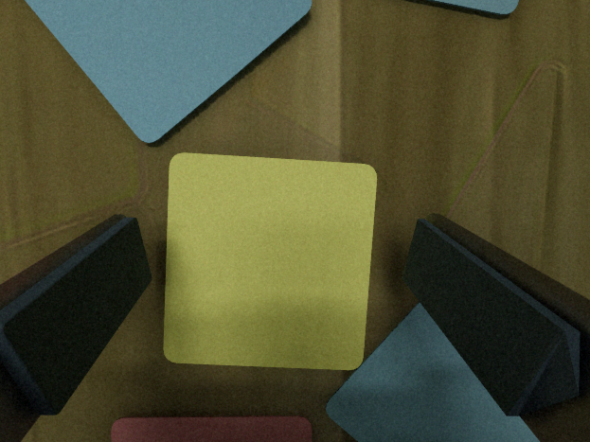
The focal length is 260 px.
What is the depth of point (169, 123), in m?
0.093
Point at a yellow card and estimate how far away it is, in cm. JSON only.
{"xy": [276, 287], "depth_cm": 9.9}
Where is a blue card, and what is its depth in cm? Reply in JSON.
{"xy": [174, 1], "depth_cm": 9.2}
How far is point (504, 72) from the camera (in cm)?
9.8
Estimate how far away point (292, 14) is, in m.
0.091
